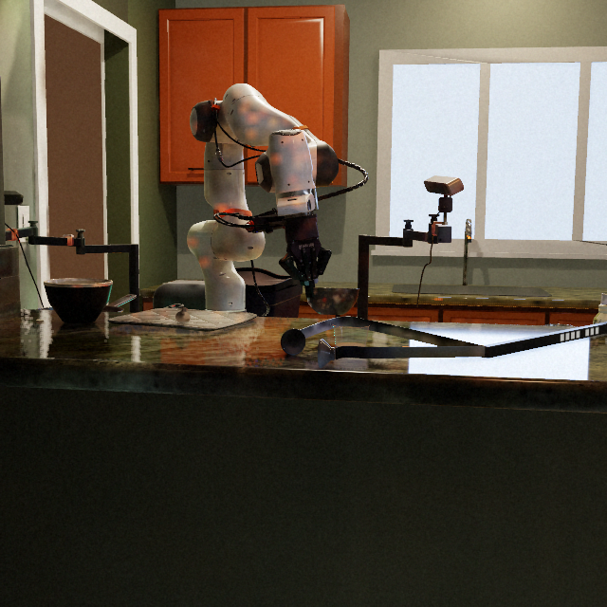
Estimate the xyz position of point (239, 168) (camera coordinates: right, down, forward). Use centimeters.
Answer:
(-17.3, -36.5, 220.8)

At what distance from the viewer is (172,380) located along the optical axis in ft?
3.35

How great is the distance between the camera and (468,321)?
3540mm

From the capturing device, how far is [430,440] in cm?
128.4

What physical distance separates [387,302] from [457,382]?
2.59 m

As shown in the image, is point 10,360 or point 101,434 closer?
point 10,360

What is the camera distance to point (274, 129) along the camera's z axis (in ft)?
6.35

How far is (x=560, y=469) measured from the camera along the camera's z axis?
1.26 m

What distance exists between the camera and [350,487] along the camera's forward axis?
1.31 metres

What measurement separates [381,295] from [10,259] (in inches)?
89.43

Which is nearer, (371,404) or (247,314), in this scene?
(371,404)

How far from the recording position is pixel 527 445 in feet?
4.15

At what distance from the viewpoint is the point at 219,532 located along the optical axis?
1.35 m

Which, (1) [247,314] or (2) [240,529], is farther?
(1) [247,314]

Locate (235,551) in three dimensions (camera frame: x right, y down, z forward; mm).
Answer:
(-112, 409, 1349)

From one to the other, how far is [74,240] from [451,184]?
1.24 m

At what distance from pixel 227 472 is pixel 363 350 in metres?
0.43

